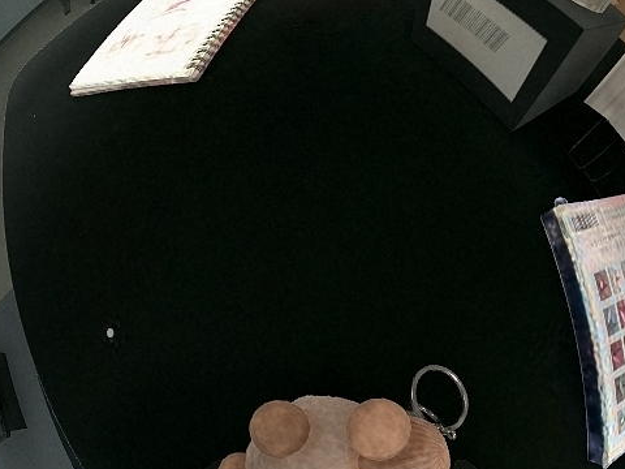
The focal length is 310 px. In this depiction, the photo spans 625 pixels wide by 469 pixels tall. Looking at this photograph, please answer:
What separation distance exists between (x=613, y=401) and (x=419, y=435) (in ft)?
0.412

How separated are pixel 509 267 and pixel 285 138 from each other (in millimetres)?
137

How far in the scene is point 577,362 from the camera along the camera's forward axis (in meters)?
0.113

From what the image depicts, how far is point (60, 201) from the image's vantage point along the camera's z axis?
173 millimetres

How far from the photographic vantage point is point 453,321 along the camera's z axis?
0.129 metres

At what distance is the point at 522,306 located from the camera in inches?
5.00

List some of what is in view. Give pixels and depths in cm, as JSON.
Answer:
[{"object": "flat rectangular box", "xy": [610, 336], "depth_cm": 9.9}, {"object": "white spiral notebook", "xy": [184, 9], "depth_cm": 22.2}, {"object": "dark grey box", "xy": [464, 13], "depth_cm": 13.6}, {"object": "plush keychain", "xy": [323, 455], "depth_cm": 7.2}]

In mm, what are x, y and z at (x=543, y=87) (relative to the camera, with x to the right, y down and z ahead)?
(119, -81, 120)

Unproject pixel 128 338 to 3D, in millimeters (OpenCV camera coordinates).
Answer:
(-98, 52, 138)

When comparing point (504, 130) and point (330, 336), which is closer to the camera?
point (330, 336)

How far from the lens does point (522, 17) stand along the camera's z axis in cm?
10.5

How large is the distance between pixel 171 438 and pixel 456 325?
0.491 ft

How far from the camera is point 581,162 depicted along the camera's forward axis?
0.133 m

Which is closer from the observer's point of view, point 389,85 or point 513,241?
point 513,241

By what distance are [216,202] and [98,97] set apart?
6.78 inches

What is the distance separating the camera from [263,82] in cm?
18.5

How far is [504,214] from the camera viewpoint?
0.144 meters
